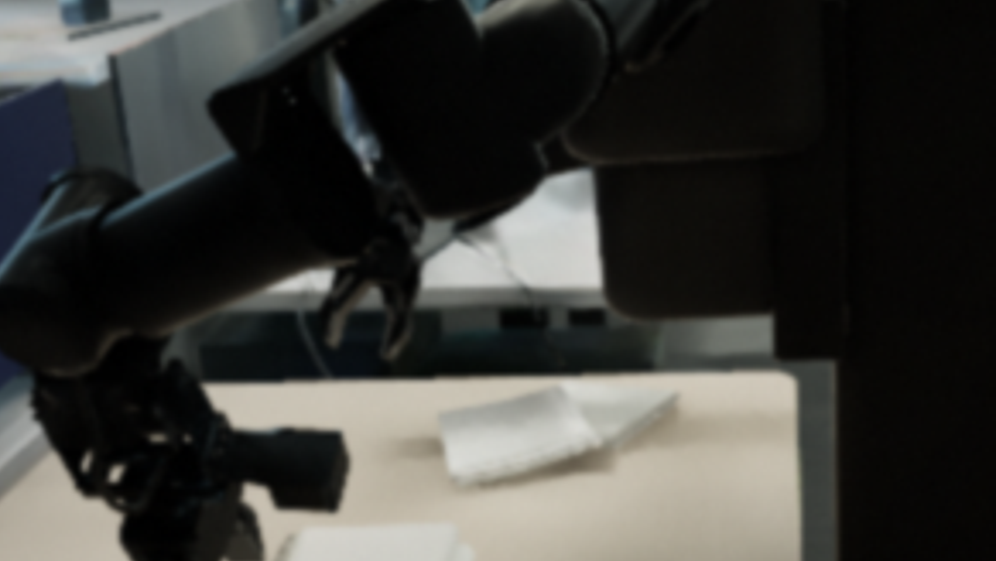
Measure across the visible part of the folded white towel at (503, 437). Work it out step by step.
Real span ≈ 15.8 cm
Edge pixels: (445, 451), (584, 420)
Span in the image = √((584 − 445)² + (451 − 420)²) = 142 px
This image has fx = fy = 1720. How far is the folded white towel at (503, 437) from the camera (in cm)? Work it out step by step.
Depth = focal length × real span / span in the image = 1720 × 15.8 / 142 = 191.4 cm
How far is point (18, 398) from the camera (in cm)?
199.3
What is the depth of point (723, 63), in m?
1.306
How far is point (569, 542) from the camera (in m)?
1.707
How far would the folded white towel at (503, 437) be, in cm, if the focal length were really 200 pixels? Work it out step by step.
Depth = focal length × real span / span in the image = 200 × 15.8 / 142 = 22.3 cm
